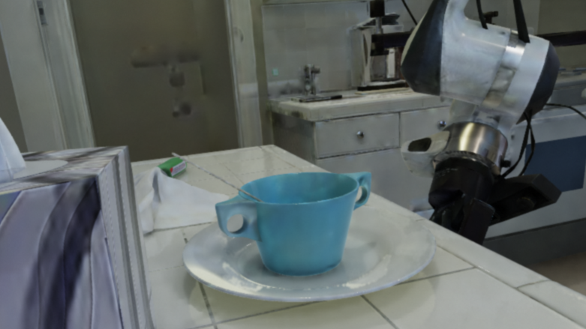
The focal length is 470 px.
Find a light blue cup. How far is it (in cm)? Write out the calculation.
Pixel: (296, 240)
Edge pixels: (218, 225), (350, 223)
Size in the image = √((350 − 218)² + (225 − 223)²) = 132 px
Actual size ≈ 10.2 cm
Depth = focal length × actual size ÷ size in the image = 470 × 10.2 ÷ 132 = 36.3 cm
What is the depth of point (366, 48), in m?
2.255
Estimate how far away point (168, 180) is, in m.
0.614
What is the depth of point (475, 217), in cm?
54.0
